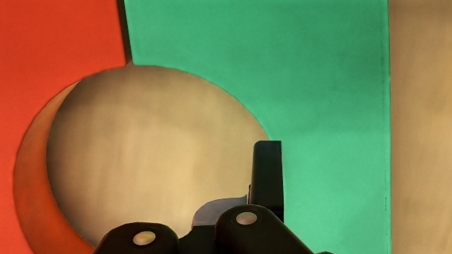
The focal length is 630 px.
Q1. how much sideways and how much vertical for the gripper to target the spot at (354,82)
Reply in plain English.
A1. Slide 0.7 cm left and 1.3 cm up.

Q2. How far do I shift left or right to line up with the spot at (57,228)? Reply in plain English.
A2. Around 10.8 cm left.

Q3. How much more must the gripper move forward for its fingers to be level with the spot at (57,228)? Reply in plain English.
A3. Roughly 4.2 cm.

